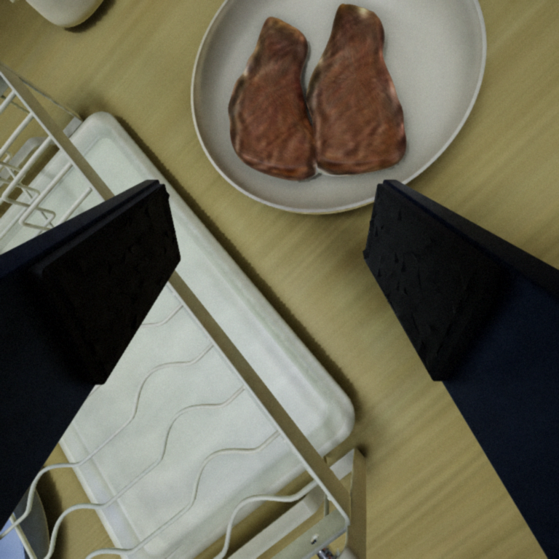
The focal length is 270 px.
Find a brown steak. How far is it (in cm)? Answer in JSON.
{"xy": [352, 115], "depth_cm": 20.5}
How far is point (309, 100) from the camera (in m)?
0.214
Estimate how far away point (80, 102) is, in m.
0.295
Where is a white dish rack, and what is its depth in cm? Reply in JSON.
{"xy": [325, 487], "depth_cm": 14.0}
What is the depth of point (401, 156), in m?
0.199
